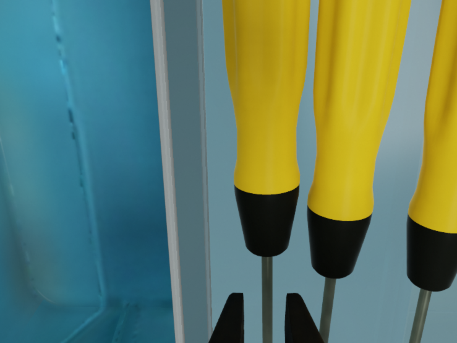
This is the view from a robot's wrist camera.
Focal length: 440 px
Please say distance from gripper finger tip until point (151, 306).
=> My estimate: 0.122 m.
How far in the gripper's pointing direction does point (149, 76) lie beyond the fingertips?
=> Something like 0.094 m.
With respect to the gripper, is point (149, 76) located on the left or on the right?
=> Left, no doubt.
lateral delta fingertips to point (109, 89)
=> Probably 0.061 m to the left.
